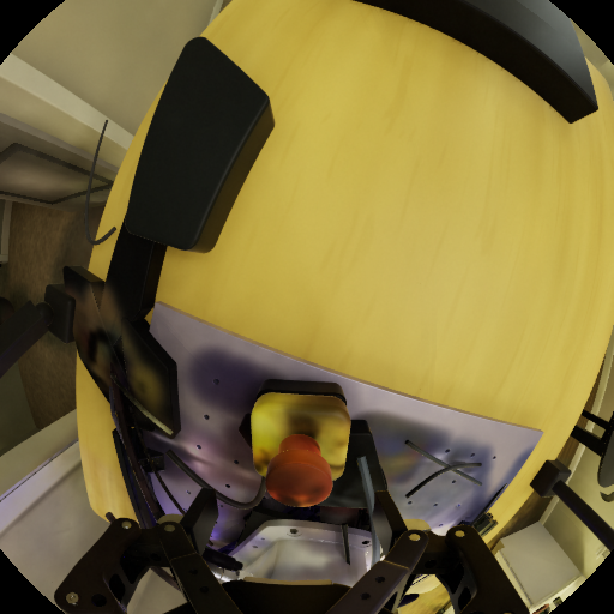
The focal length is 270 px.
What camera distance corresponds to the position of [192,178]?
0.548 ft

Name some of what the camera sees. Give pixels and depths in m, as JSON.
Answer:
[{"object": "stop button", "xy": [300, 470], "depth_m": 0.129}]

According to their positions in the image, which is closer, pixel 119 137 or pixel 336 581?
pixel 336 581

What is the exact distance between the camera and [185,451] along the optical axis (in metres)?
0.229

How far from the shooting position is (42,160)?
1.517ft

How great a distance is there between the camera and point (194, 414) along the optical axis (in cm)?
22.3

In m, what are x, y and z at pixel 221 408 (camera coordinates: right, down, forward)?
(-0.077, 0.091, 0.222)

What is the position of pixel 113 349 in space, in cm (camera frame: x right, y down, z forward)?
(-17.9, 3.9, 20.2)

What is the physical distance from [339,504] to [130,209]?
319 mm

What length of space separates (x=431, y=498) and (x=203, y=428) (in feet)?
0.874

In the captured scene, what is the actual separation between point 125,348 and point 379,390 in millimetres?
227

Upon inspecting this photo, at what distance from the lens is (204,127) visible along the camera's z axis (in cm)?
16.2

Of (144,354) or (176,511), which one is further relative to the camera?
(176,511)

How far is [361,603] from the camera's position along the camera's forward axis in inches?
1.63

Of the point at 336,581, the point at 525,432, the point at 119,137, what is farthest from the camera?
the point at 119,137

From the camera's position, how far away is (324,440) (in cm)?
17.0

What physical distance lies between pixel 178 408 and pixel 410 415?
216mm

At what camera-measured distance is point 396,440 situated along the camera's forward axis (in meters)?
0.224
